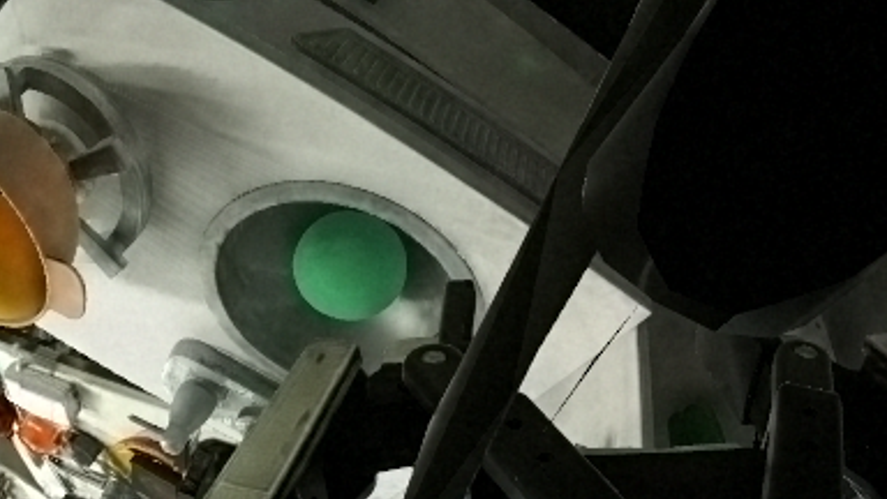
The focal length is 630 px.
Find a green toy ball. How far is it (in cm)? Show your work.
Location: (347, 257)
Edge pixels: (293, 265), (406, 265)
Size in pixels = 406 - 293 = 113 px
True size ≈ 6.2 cm
Distance = focal length * true size / size in pixels = 630 * 6.2 / 113 = 34.6 cm
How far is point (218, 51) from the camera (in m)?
0.244
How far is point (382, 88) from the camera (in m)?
0.285
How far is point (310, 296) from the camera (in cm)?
34.0
